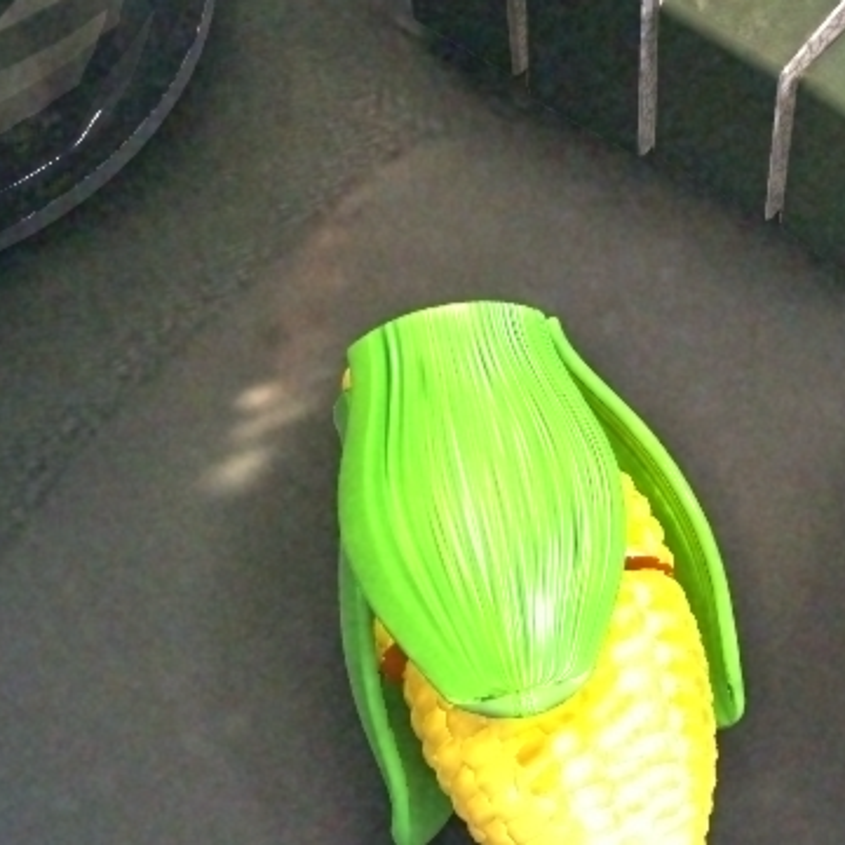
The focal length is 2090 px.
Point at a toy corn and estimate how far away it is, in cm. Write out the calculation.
Pixel: (470, 440)
Endpoints: (338, 509), (626, 509)
Size in the image = 626 - 338 = 288 px
Physical size ≈ 3.4 cm
Distance from the camera = focal length · physical size / size in the image = 2090 · 3.4 / 288 = 24.7 cm
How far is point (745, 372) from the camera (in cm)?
30.2
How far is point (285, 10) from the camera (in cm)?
33.2
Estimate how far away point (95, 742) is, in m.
0.273
